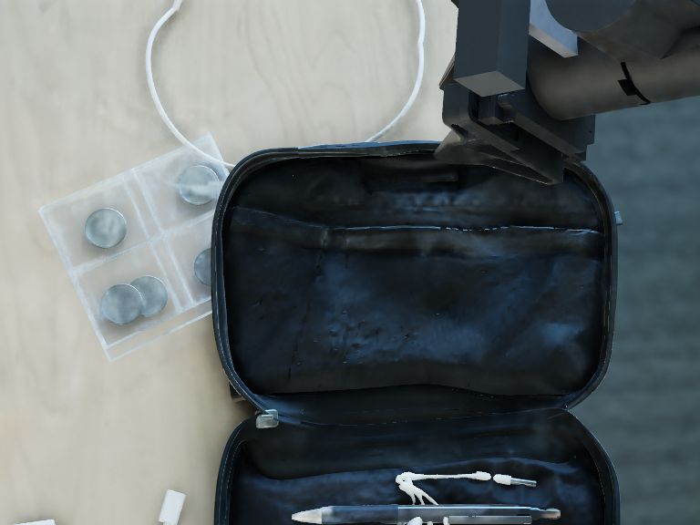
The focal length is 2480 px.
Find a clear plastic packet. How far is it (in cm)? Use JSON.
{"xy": [124, 253], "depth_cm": 142.0}
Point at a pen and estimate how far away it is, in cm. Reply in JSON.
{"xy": [494, 518], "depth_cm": 134.9}
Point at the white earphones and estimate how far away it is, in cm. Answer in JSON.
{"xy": [410, 487], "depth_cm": 135.9}
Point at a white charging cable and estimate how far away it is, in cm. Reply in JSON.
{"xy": [154, 94], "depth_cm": 144.1}
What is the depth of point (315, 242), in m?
1.406
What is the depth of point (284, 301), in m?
1.397
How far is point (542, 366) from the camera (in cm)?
137.9
